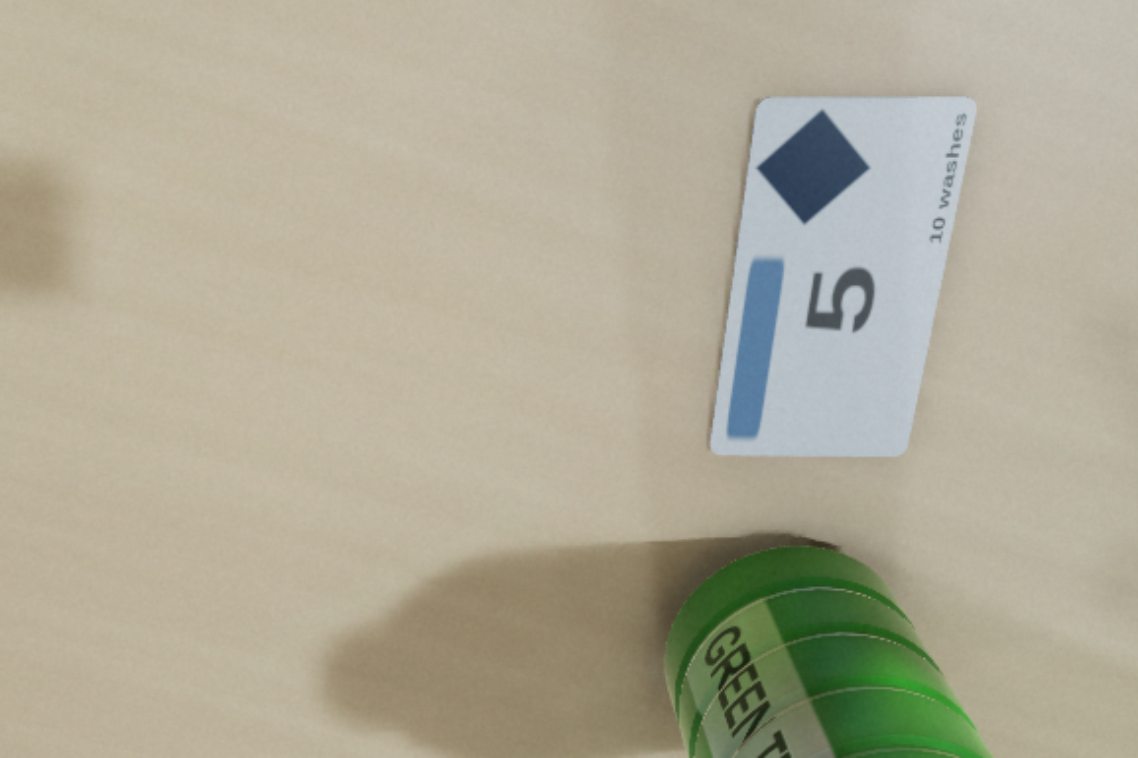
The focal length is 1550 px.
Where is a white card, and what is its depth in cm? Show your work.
Pixel: (863, 276)
Edges: (818, 456), (867, 96)
Size in pixels = √((867 - 818)² + (456 - 96)²) = 363 px
Actual size ≈ 8.5 cm
Distance from the camera = focal length × actual size / size in pixels = 1550 × 8.5 / 363 = 36.3 cm
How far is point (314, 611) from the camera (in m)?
0.406
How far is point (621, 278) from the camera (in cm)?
36.5
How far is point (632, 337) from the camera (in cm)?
37.2
